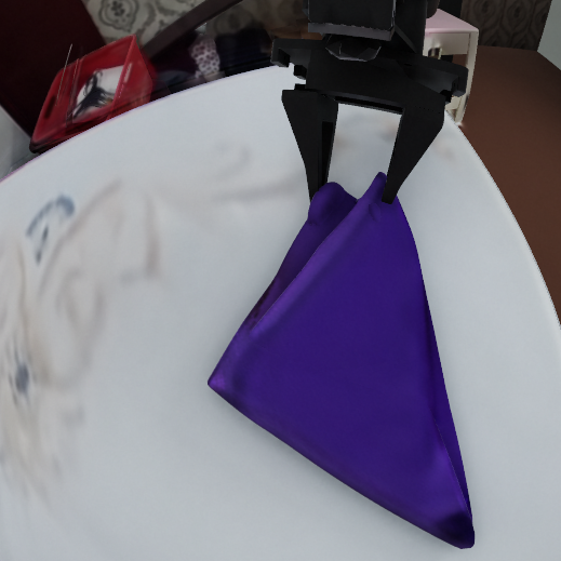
Query: In this image, is the folded purple napkin at (350, 412) over 0.2 m away from the camera?
Options: Yes | No
Result: No
Query: Is the camera more than 0.07 m away from the spot at (326, 453)?
Options: Yes | No
Result: Yes
Query: Quick one: depth of the spot at (339, 255)?
Options: 0.07 m | 0.24 m | 0.16 m | 0.11 m
Result: 0.16 m
Query: Relative to the camera, is the spot at (341, 205) farther off than the spot at (362, 476)?
Options: No | Yes
Result: Yes
Query: How much is the distance from the folded purple napkin at (350, 412) to the spot at (362, 476)?
Options: 0.02 m | 0.03 m | 0.07 m
Result: 0.03 m
Query: the camera and the spot at (470, 529) more than 0.2 m apart?
Options: No | Yes
Result: No
Query: Depth-wise, which is further back, the spot at (410, 289) or the spot at (388, 53)?
Options: the spot at (410, 289) | the spot at (388, 53)
Result: the spot at (410, 289)
